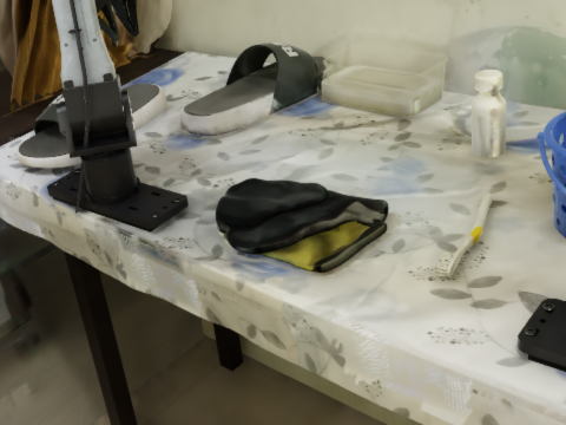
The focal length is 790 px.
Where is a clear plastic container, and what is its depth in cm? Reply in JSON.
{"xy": [402, 70], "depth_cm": 117.9}
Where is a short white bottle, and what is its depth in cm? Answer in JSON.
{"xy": [492, 135], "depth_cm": 94.5}
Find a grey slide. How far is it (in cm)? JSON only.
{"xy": [289, 76], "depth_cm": 118.2}
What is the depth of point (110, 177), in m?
0.953
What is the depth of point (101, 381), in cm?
155.8
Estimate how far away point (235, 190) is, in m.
0.934
